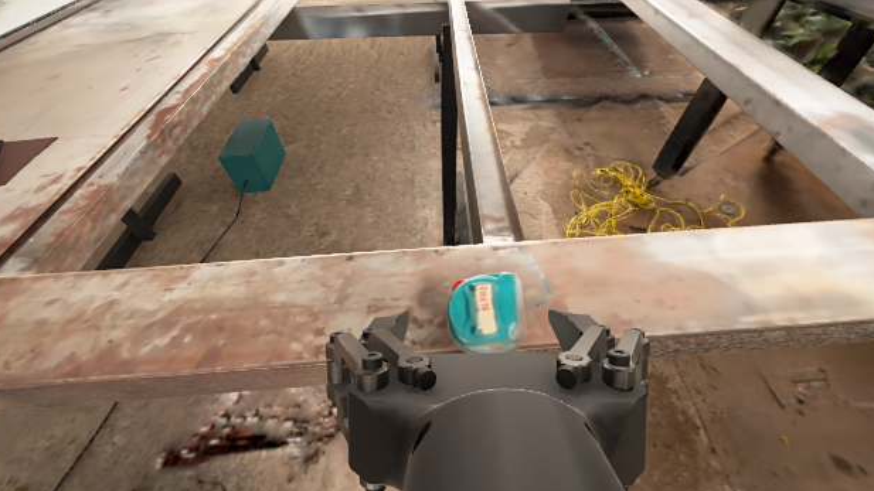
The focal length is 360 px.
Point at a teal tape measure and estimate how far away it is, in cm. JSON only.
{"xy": [473, 320], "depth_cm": 25.1}
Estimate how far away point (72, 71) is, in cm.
62.1
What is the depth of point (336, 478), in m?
1.023
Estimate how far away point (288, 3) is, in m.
0.935
